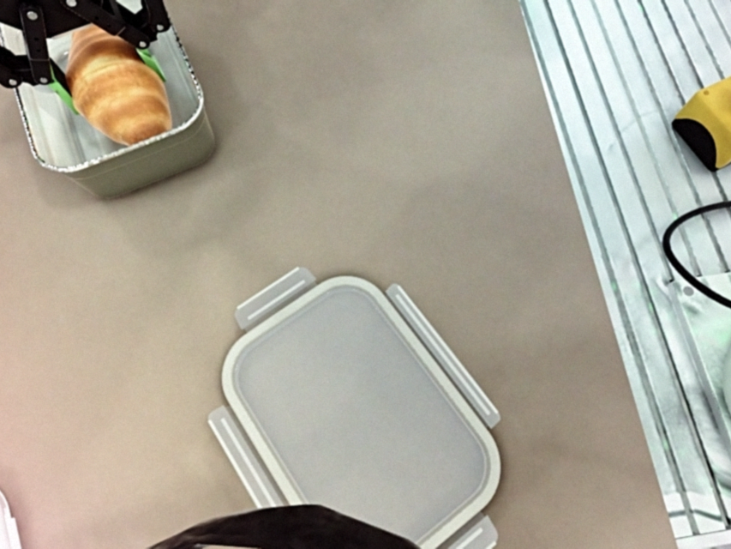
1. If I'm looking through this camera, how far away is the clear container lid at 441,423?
Looking through the camera, the clear container lid at 441,423 is about 33.9 cm away.
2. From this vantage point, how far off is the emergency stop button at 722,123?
Along the camera's viewing axis, the emergency stop button at 722,123 is 50.4 cm out.
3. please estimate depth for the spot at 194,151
The photo places the spot at 194,151 at a depth of 40.6 cm.
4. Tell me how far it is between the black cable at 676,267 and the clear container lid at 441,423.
In the real scene, the black cable at 676,267 and the clear container lid at 441,423 are separated by 27.8 cm, point to point.
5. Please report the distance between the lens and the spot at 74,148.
The photo places the spot at 74,148 at a depth of 43.3 cm.
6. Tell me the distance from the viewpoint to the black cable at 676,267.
In this image, the depth of the black cable at 676,267 is roughly 44.7 cm.
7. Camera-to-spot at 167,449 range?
Along the camera's viewing axis, the spot at 167,449 is 35.1 cm out.
